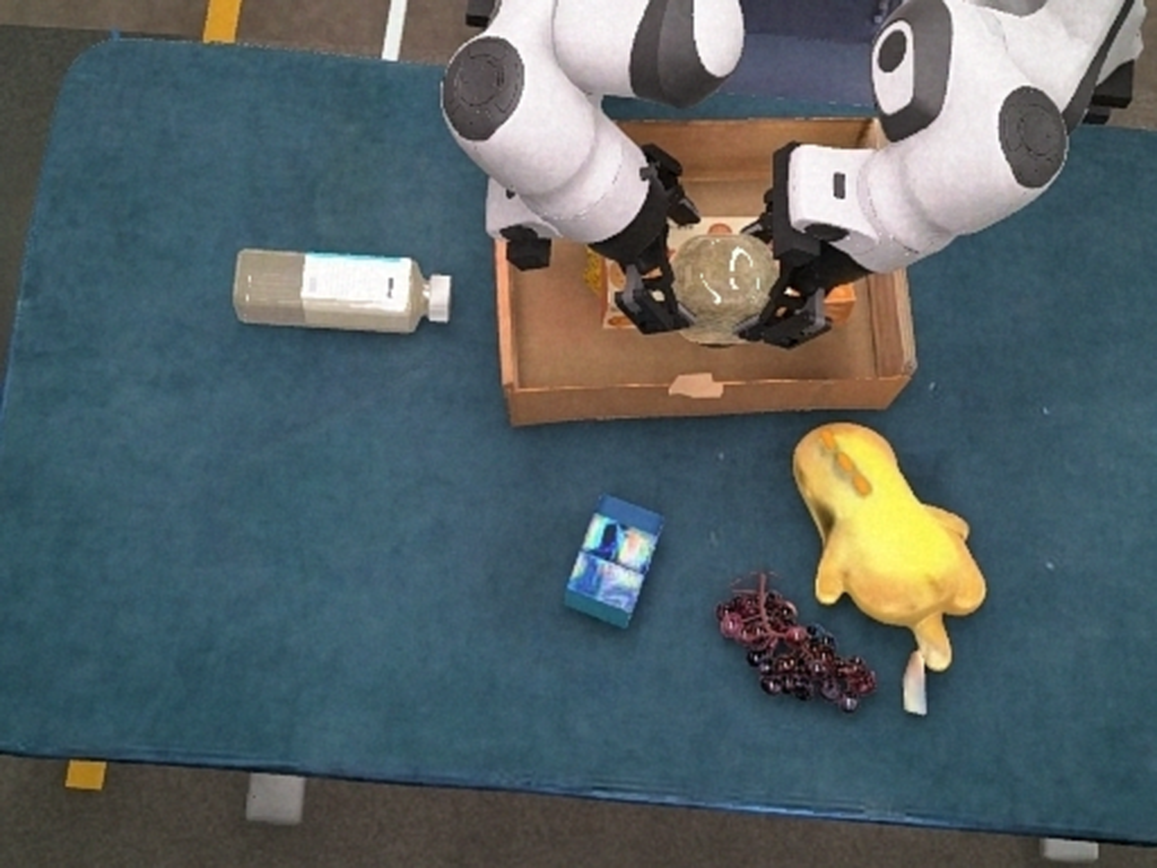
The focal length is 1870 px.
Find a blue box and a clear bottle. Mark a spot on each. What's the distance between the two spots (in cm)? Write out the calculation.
Blue box: at (618, 559), depth ≈ 164.6 cm
Clear bottle: at (270, 288), depth ≈ 172.3 cm
Difference in the image plane ≈ 40.2 cm
Depth difference = 172.3 − 164.6 = 7.7 cm
Total distance = √(difference in the image plane² + depth difference²) = √(40.2² + 7.7²) = 40.9 cm
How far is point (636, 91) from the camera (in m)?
1.300
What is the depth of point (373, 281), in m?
1.729
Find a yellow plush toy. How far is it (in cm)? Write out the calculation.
Pixel: (920, 561)
Edge pixels: (798, 443), (944, 627)
Span in pixels = √((944 − 798)² + (627 − 443)²) = 235 px
Real span ≈ 20.8 cm
Distance from the camera = focal length × real span ÷ span in pixels = 1870 × 20.8 ÷ 235 = 165.5 cm
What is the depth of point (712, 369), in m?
1.770
